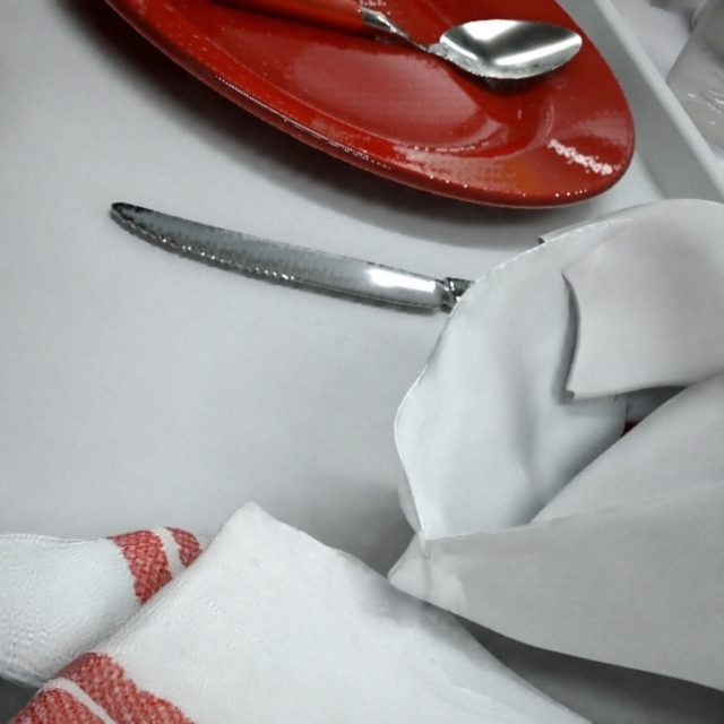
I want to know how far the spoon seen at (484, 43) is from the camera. 54.1cm
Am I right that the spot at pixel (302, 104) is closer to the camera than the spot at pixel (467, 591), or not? no
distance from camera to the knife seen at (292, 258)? 36.8cm
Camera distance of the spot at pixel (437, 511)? 24.8cm
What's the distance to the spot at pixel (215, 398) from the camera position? 31.6cm
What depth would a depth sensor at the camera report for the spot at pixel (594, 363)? 27.5cm
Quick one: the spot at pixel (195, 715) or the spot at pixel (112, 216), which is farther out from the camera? the spot at pixel (112, 216)
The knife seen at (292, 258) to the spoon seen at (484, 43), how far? 21.8cm
